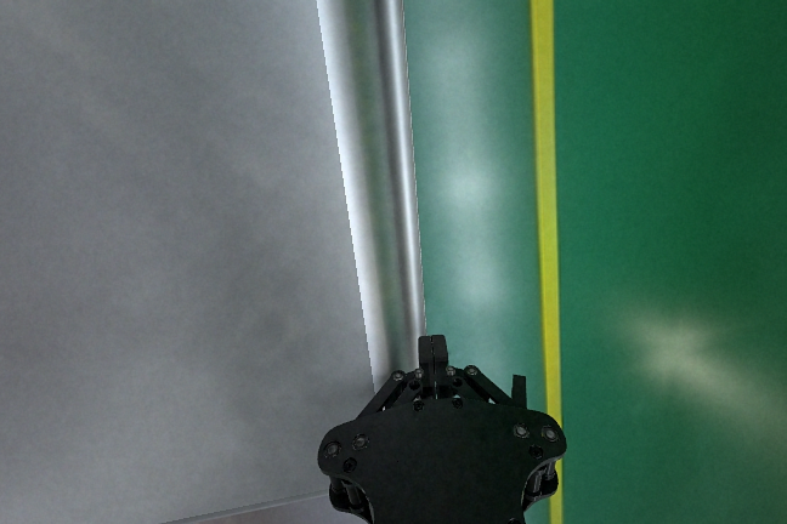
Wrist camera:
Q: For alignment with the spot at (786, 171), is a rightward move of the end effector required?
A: yep
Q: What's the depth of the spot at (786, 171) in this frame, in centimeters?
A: 28.2 cm
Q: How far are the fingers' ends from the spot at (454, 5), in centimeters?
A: 23.4 cm
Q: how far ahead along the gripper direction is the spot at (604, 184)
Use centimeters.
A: 12.5 cm
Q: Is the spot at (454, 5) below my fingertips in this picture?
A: nope
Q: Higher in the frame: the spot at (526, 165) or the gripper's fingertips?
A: the spot at (526, 165)
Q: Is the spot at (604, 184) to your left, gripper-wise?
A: nope
